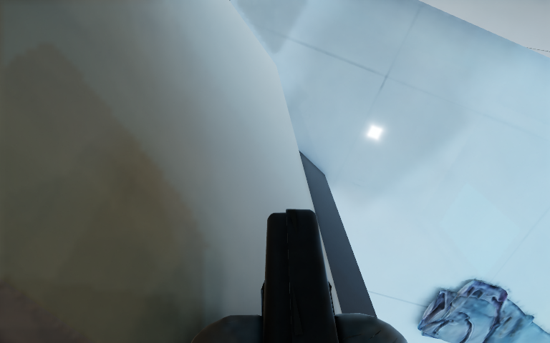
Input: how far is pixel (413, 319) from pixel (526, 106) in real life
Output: Just about 0.725m.
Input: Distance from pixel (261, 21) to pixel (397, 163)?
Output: That's roughly 0.483m.
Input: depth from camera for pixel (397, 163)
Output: Pixel (397, 163) sits about 0.921m away.
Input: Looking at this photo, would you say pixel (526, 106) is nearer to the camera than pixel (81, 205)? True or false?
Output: False.
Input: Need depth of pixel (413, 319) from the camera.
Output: Roughly 1.167m from the viewpoint.
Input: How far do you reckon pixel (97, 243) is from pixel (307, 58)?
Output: About 0.792m, straight-line.
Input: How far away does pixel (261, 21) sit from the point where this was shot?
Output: I'd say 0.763m.
